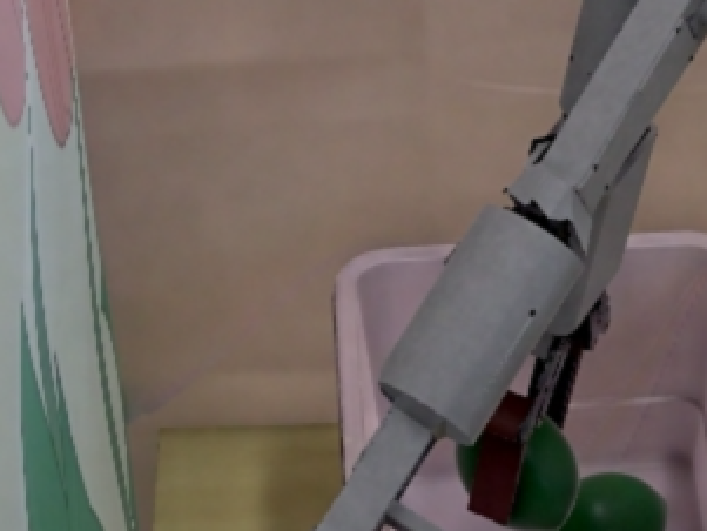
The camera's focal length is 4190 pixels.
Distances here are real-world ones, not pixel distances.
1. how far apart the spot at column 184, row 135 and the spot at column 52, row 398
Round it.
1 ft
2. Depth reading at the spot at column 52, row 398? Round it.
6 ft
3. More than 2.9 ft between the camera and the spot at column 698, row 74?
yep
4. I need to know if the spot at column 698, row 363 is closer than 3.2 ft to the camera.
nope
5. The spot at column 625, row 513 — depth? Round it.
7 ft
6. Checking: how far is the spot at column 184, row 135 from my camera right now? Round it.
7 ft
